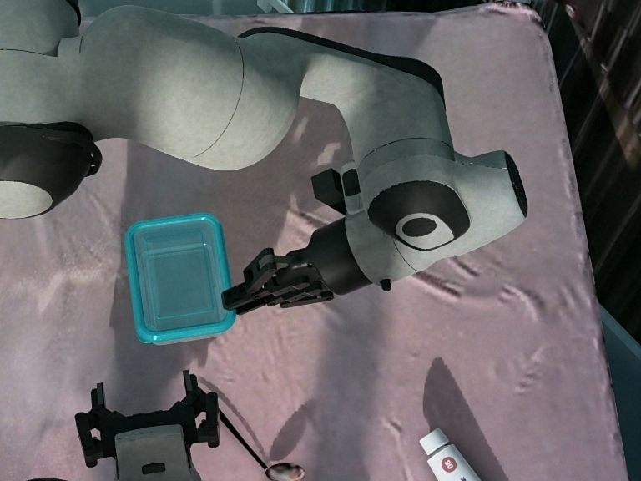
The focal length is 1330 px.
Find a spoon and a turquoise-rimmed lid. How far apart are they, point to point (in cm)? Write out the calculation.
Spoon: at (290, 474), depth ~ 141.1 cm
Turquoise-rimmed lid: at (167, 291), depth ~ 144.4 cm
Difference in the image plane ~ 23.6 cm
Depth difference = 144.4 - 141.1 = 3.3 cm
Straight-line distance = sqrt(difference in the image plane**2 + depth difference**2) = sqrt(23.6**2 + 3.3**2) = 23.8 cm
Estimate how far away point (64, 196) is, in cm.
103.7
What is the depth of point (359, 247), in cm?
133.0
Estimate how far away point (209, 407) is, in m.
1.370
